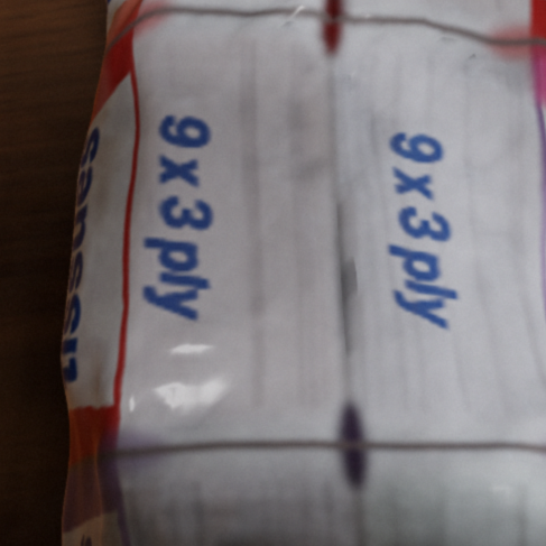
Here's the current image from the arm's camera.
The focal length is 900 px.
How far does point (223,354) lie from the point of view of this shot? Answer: 10.1 centimeters
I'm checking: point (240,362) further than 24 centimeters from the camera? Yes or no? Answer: no
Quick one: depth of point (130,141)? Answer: 11.1 centimeters
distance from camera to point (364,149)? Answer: 11.5 centimeters
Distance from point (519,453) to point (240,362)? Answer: 3.2 centimeters
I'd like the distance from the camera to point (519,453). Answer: 10.0 centimeters
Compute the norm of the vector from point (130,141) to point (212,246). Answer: 1.8 centimeters
